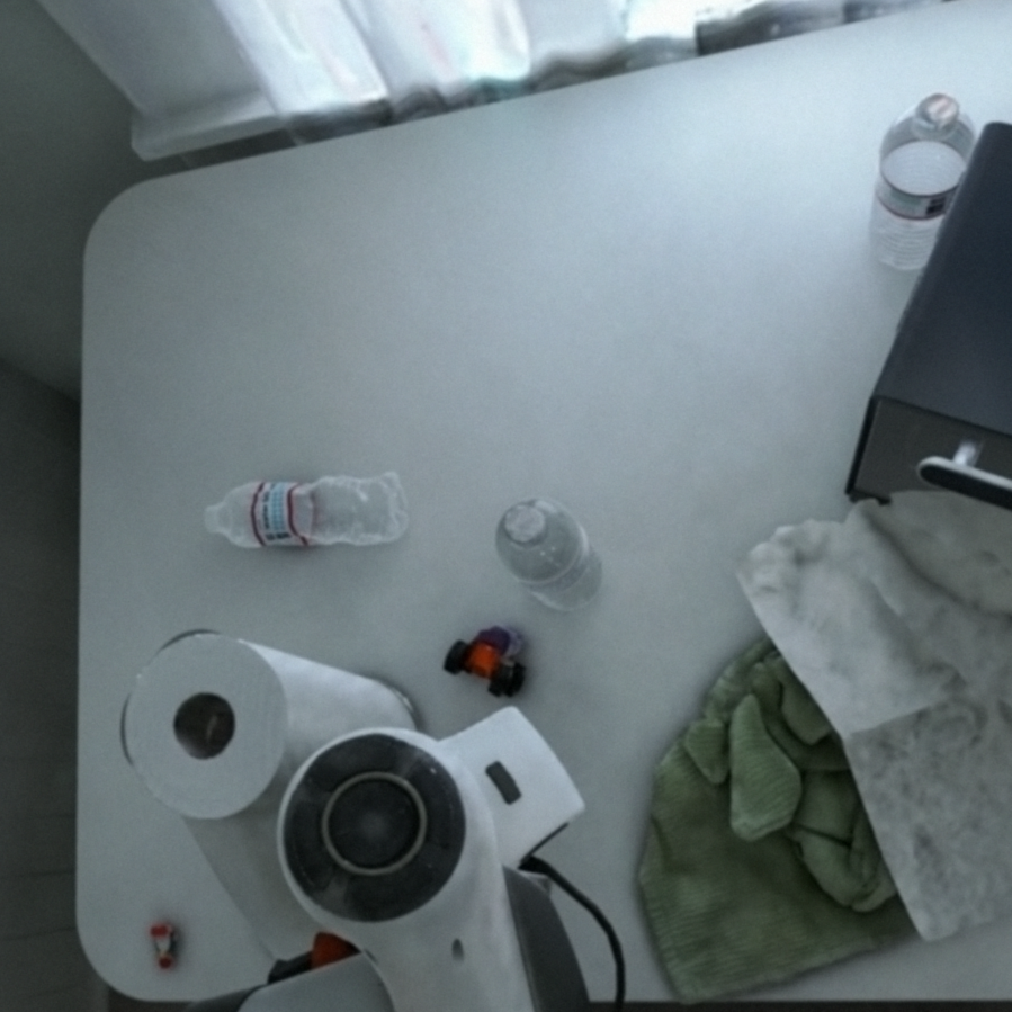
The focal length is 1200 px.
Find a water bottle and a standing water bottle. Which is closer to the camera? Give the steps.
Water bottle: at (368, 513), depth ≈ 102.6 cm
Standing water bottle: at (576, 572), depth ≈ 89.3 cm
Comparison: 89.3 < 102.6
Answer: standing water bottle
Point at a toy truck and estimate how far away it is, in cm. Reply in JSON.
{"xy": [469, 659], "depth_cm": 96.9}
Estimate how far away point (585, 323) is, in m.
1.059
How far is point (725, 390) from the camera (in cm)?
100.8
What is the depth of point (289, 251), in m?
1.171
